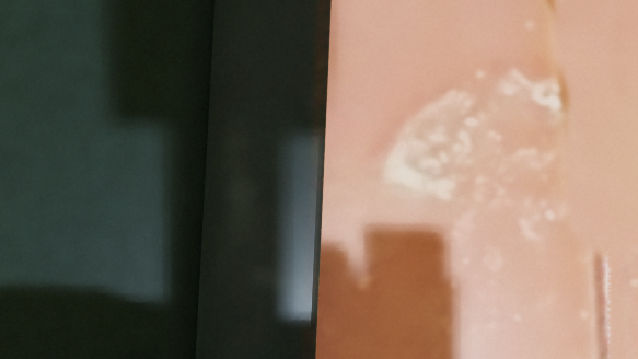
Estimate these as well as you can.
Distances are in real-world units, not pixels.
distance from the point at (x=22, y=210) to the point at (x=188, y=192) is roughly 0.03m
Looking through the camera, the point at (x=58, y=107) is about 0.14m away.
The distance from the camera to the point at (x=204, y=30) comes out to 0.14m.
The distance separating the point at (x=58, y=107) and the point at (x=130, y=319) is roughly 0.04m.
The distance from the camera to the point at (x=130, y=319) is 0.14m.
Relative to the camera, the point at (x=225, y=198) sits at a depth of 0.13m.
The direct distance between the point at (x=48, y=343) and the point at (x=204, y=30) works out to 0.06m.
